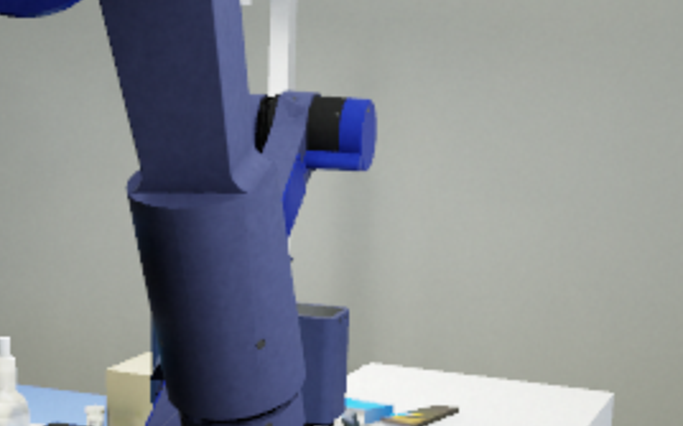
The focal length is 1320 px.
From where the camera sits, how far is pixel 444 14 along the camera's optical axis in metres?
1.697

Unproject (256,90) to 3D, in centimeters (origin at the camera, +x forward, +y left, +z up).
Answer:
(177.1, 11.0, 15.9)

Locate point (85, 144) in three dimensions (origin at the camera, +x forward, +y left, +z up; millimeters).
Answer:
(1839, 343, 91)

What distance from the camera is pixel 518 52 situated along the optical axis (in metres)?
1.679

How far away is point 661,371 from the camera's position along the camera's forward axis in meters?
1.679

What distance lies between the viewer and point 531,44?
167.4 centimetres

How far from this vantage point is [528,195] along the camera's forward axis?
1.697 m

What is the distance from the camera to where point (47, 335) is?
1.887 meters

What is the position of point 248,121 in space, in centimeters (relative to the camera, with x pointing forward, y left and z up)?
(65.5, 4.4, 4.4)

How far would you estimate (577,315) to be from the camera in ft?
5.572

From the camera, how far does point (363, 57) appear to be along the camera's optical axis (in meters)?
1.730

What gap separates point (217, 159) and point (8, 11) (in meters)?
0.163

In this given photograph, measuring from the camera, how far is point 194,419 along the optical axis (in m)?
0.690
